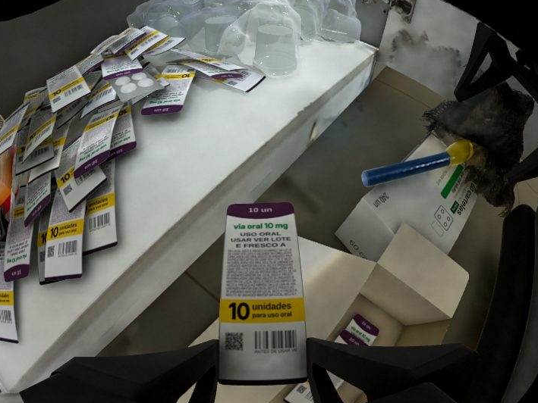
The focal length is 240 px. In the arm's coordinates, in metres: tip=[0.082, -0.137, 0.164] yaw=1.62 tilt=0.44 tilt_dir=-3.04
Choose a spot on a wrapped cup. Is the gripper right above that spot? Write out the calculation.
Wrapped cup: pixel (205, 32)
Going straight down, the gripper lands at: (260, 338)
Offset right in the image ≈ -0.057 m
Offset up in the image ≈ 0.275 m
Image right, in the arm's axes = (cos(yaw), sin(yaw)) = (cos(1.62), sin(1.62)) = (-0.049, 0.999)
Image up, in the arm's axes = (-sin(yaw), cos(yaw)) = (-0.999, -0.049)
Move = offset right × image right + offset up × image up = -0.057 × (-0.049, 0.999) + 0.275 × (-0.999, -0.049) = (-0.272, -0.070) m
New position = tip + move = (0.082, -0.137) + (-0.272, -0.070) = (-0.190, -0.207) m
Length of the move = √((-0.272)² + (-0.070)²) = 0.281 m
Lined up (within 0.02 m)? 0.281 ≥ 0.02, so no
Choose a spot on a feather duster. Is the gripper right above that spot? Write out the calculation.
Feather duster: pixel (486, 127)
Going straight down, the gripper lands at: (260, 338)
Offset right in the image ≈ 0.277 m
Offset up in the image ≈ 0.173 m
Image right, in the arm's axes = (cos(yaw), sin(yaw)) = (cos(1.62), sin(1.62)) = (-0.049, 0.999)
Image up, in the arm's axes = (-sin(yaw), cos(yaw)) = (-0.999, -0.049)
Move = offset right × image right + offset up × image up = 0.277 × (-0.049, 0.999) + 0.173 × (-0.999, -0.049) = (-0.186, 0.268) m
New position = tip + move = (0.082, -0.137) + (-0.186, 0.268) = (-0.104, 0.131) m
Length of the move = √((-0.186)² + 0.268²) = 0.326 m
Lined up (within 0.02 m)? 0.326 ≥ 0.02, so no
